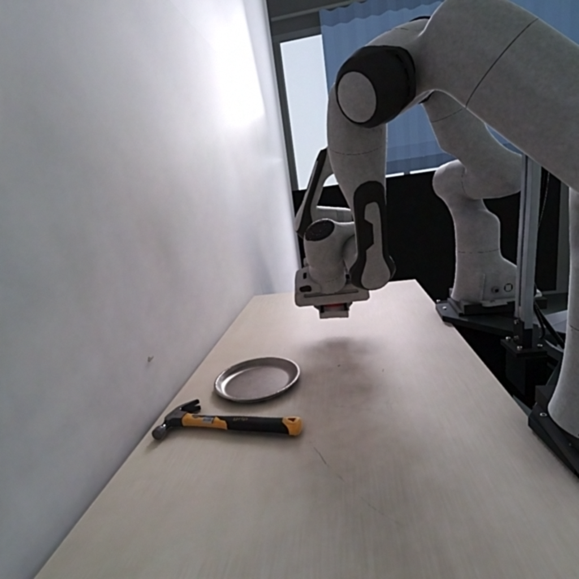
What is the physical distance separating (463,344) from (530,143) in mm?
591

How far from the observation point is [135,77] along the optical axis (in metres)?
0.829

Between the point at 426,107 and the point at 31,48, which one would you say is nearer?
the point at 31,48

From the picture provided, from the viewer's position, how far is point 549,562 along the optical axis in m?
0.394

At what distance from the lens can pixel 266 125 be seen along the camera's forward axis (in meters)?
2.384

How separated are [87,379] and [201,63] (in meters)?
1.153

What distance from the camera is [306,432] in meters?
0.663

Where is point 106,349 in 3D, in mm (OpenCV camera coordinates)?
(-319, 105, 638)

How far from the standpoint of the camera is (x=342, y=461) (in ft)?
1.910

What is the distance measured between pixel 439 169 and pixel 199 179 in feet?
2.345

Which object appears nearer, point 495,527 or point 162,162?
point 495,527

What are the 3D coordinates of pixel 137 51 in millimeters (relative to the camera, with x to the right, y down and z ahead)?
(-351, -550, 849)

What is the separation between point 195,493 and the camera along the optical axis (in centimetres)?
56.0

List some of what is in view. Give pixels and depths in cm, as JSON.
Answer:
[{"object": "silver metal plate", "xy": [277, 371], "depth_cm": 91.0}]

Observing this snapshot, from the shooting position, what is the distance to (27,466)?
18.47 inches

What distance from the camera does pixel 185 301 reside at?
96.5cm

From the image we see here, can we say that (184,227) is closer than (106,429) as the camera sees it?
No

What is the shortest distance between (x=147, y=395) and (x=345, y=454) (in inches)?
16.22
